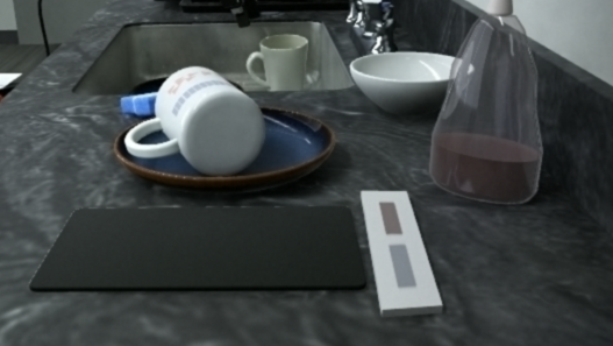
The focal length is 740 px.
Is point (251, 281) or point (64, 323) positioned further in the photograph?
point (251, 281)

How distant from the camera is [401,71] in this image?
3.140 feet

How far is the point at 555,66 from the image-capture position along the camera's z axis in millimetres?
698

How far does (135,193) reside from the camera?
0.667 metres

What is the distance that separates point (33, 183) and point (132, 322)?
0.275 m

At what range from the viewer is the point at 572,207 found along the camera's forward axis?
64.6 cm

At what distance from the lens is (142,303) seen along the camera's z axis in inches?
19.48

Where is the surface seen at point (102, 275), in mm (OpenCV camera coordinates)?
(-146, 73, 521)

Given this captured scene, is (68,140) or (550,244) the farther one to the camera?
(68,140)

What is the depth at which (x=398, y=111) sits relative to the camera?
0.877 m

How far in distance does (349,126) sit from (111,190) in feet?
0.974

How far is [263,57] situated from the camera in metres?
1.393

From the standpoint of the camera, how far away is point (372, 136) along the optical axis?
0.816m

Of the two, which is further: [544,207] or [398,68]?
[398,68]

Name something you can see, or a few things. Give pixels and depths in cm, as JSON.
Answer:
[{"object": "white bowl", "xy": [398, 89], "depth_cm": 83.6}, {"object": "black mat", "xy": [284, 244], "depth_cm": 56.9}, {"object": "bottle", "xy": [469, 139], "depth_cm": 64.4}, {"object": "cream mug", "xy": [292, 66], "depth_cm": 138.8}, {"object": "flat white block", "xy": [404, 279], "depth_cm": 51.8}, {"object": "white cup", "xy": [209, 121], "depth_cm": 66.0}]

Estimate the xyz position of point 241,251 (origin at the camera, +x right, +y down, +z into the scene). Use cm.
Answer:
(-4.9, 5.9, 55.8)

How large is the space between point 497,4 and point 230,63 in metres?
0.938

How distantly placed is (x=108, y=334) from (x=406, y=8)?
1014mm
